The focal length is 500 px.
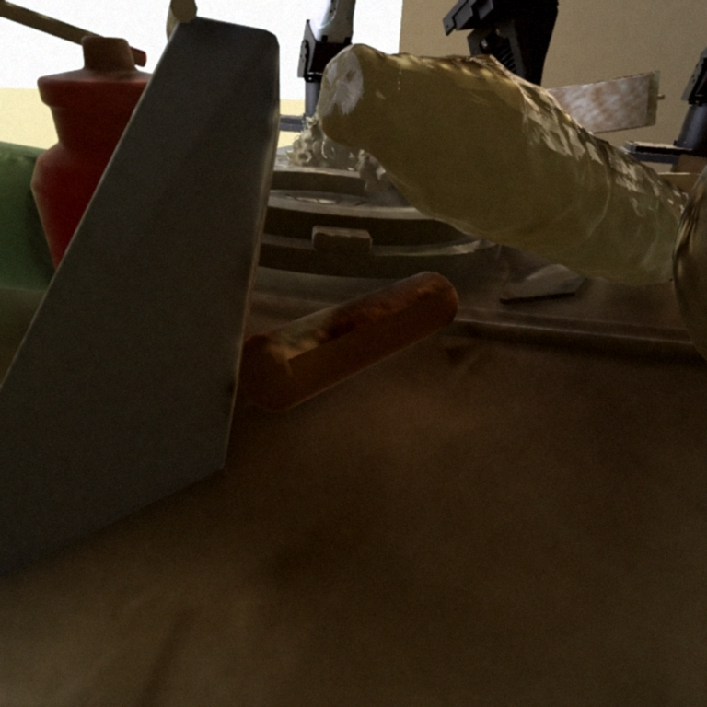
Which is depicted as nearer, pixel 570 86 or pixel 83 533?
pixel 83 533

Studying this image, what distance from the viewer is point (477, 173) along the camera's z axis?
161 millimetres

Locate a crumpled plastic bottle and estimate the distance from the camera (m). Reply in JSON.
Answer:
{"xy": [559, 185], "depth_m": 0.175}

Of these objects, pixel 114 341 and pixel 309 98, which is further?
pixel 309 98

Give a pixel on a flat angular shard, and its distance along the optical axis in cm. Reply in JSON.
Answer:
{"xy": [541, 289], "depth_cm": 26.2}

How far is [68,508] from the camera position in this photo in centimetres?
11.1

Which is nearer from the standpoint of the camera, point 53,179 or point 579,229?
point 53,179

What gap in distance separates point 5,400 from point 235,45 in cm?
8.7

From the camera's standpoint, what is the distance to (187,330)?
115mm

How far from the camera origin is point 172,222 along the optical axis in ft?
0.341

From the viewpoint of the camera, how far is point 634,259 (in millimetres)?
230

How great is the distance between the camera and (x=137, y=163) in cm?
10.6

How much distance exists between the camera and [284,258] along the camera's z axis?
238 millimetres

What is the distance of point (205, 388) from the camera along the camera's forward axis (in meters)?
0.125

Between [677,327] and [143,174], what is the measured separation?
23.8 cm

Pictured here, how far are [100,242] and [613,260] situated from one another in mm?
211

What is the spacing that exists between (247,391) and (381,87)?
0.324 feet

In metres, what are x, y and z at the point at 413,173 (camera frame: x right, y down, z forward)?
(0.020, -0.058, 0.162)

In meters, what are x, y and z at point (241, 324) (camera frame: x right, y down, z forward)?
(-0.028, -0.007, 0.125)
